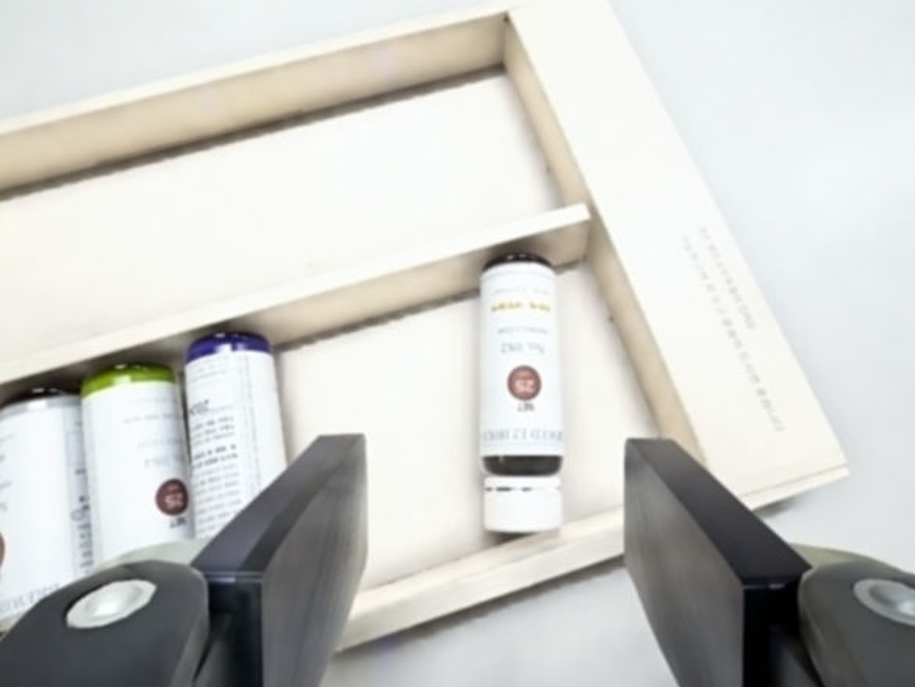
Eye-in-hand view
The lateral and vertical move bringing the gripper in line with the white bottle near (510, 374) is 0.2 in to the right and 0.2 in up.
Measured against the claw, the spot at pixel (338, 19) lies left.
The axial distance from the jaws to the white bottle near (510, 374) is 2.4 in.
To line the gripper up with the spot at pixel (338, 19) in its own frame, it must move 5.5 in up.
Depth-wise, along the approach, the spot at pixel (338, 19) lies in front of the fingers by 5.9 in.
